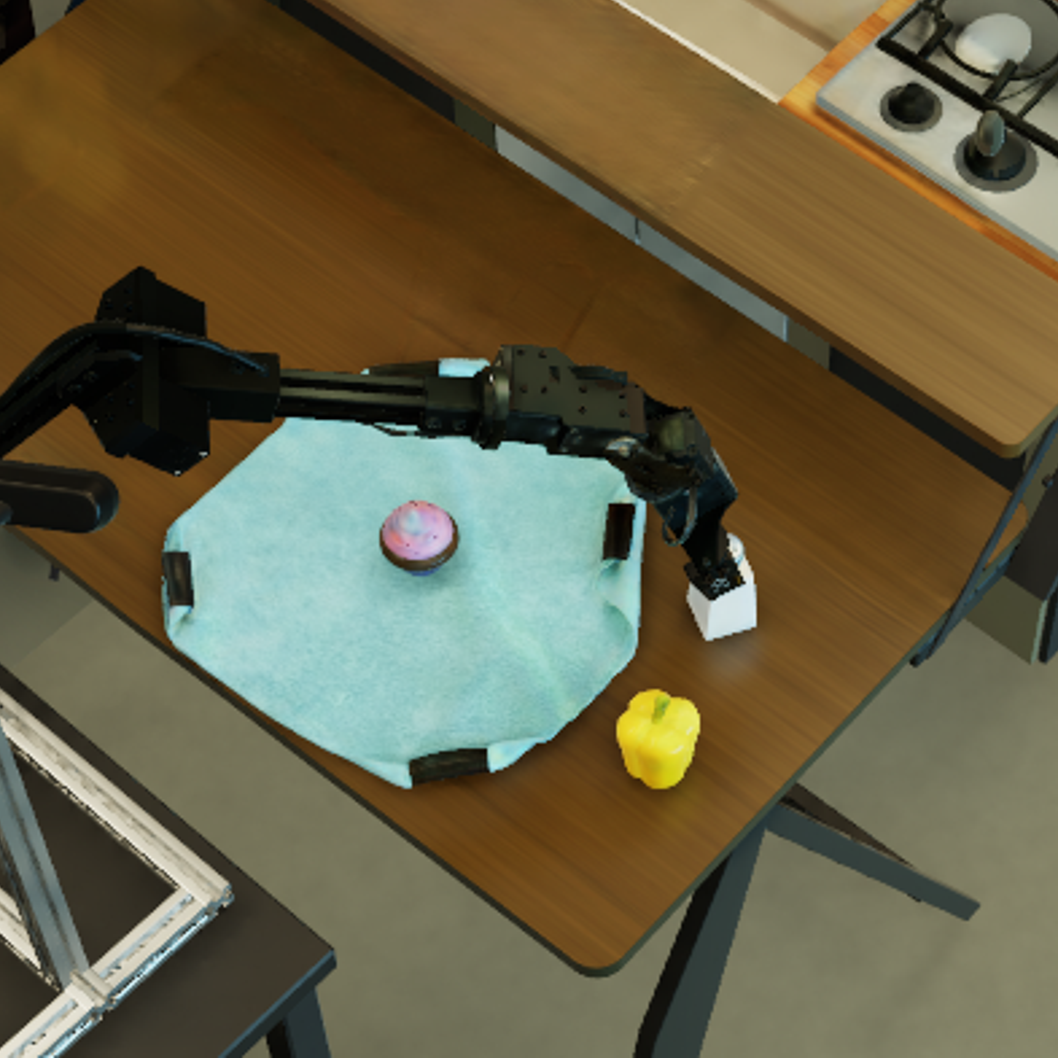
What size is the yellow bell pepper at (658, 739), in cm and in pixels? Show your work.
Actual size: about 4.8 cm
Opposite edges: (617, 724), (691, 752)
Apparent size = sqrt((691 - 617)^2 + (752 - 724)^2) = 79 px
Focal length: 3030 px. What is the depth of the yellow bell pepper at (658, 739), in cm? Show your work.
Distance = focal length * actual size / apparent size = 3030 * 4.8 / 79 = 184.1 cm
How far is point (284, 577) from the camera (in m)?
1.941
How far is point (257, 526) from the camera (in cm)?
196.3
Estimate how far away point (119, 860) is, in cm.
180.2
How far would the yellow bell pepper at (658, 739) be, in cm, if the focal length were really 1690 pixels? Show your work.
Distance = focal length * actual size / apparent size = 1690 * 4.8 / 79 = 102.7 cm
